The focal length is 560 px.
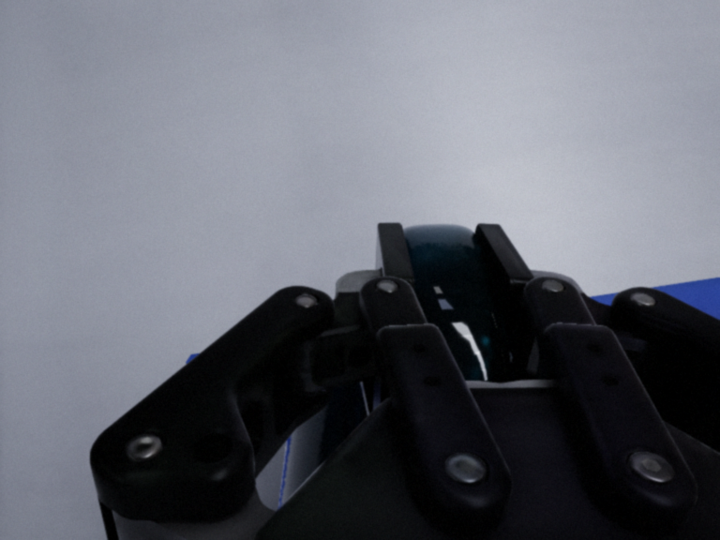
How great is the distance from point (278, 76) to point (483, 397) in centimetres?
30.7

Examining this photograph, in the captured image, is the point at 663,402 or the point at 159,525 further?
the point at 663,402

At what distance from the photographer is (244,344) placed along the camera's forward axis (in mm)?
105

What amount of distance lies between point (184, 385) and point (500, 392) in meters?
0.054

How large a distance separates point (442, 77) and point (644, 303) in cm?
26.5

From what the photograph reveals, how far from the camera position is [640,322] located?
118 millimetres

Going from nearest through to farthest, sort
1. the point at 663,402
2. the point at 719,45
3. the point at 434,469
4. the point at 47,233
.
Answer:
the point at 434,469 < the point at 663,402 < the point at 47,233 < the point at 719,45

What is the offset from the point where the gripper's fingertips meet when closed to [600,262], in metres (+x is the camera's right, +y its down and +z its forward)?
(0.111, 0.001, 0.139)

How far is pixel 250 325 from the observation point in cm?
11.0

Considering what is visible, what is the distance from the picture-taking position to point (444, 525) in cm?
7.2

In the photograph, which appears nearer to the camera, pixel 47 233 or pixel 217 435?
pixel 217 435

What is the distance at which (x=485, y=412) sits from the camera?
0.307 feet

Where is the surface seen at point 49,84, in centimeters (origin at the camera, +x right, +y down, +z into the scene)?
(-20.1, -12.0, 36.1)

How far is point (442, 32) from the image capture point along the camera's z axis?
363 millimetres

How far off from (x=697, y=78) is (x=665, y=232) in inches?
4.28

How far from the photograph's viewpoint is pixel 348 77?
0.355 metres

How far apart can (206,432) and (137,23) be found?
0.367 meters

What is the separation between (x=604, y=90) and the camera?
1.134 ft

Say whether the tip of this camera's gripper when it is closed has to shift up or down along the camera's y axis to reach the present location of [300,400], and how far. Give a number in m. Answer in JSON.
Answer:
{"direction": "down", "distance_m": 0.035}

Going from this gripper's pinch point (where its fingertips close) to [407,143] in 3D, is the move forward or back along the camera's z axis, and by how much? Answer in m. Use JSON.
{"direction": "forward", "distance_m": 0.166}

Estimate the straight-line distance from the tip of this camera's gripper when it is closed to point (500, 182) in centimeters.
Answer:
17.4

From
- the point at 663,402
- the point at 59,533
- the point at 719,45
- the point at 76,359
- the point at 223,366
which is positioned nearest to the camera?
the point at 223,366

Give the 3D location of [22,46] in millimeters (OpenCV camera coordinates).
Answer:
(-224, -148, 371)

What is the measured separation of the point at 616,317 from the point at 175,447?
9.5 centimetres

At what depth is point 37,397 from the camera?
299 mm

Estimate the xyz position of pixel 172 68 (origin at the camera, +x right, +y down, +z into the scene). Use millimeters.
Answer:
(-122, -130, 361)
